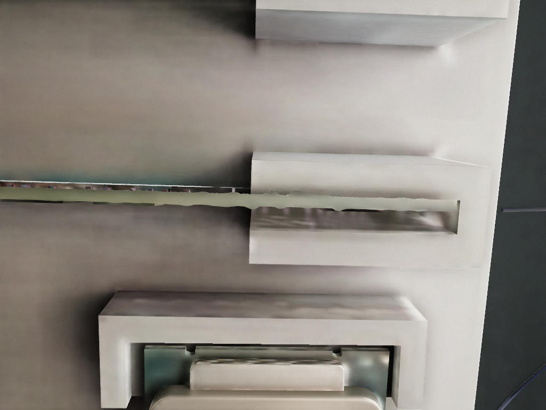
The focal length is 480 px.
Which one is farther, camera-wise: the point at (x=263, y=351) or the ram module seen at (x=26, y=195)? The point at (x=263, y=351)
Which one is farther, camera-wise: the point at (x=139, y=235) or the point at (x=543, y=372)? The point at (x=543, y=372)
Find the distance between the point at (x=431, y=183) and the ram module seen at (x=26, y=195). 2.2in
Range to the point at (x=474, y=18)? 2.6in
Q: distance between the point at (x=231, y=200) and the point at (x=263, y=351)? 1.4in
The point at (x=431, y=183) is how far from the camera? 2.7in
